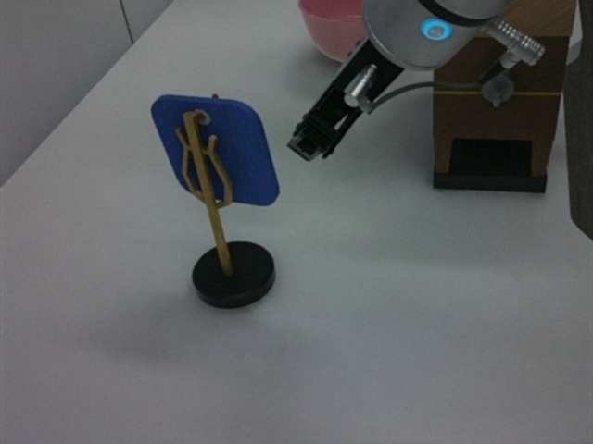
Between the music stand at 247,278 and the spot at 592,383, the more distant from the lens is the music stand at 247,278.
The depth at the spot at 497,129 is 23.0 inches.
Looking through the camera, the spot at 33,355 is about 21.4 inches away.
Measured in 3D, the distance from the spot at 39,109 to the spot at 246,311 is 16.5 inches.
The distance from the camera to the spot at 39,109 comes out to 31.7 inches.
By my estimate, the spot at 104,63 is 36.6 inches from the camera.
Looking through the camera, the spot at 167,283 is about 23.2 inches away.
